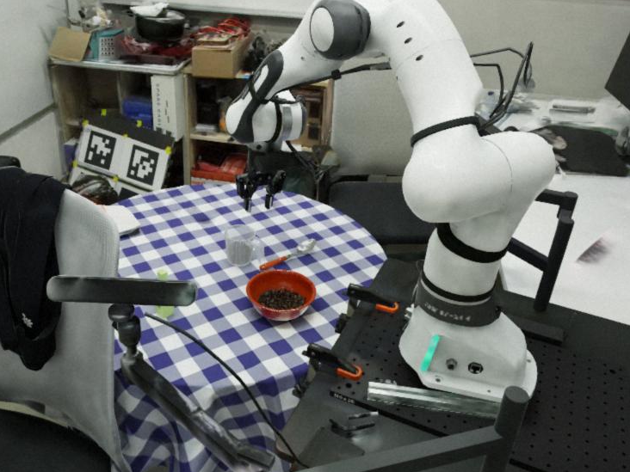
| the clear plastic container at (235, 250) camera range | 1.54 metres. |
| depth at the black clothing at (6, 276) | 1.17 metres. |
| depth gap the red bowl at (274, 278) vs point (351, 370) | 0.43 metres. |
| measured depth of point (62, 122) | 3.03 metres. |
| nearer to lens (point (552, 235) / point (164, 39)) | Point (552, 235). |
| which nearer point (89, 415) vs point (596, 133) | Point (89, 415). |
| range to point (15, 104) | 2.66 metres. |
